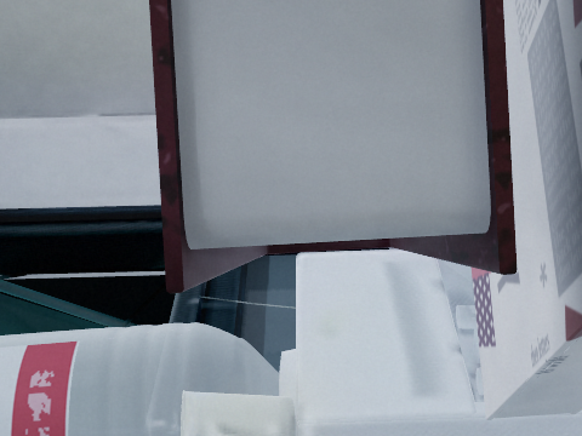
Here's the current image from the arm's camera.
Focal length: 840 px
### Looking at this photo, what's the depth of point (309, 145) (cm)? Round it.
10 centimeters

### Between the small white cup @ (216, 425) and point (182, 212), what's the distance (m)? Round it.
0.68 meters

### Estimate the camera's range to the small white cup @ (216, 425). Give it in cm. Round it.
75 centimeters

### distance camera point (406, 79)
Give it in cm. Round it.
10 centimeters

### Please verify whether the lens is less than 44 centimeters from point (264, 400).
nope

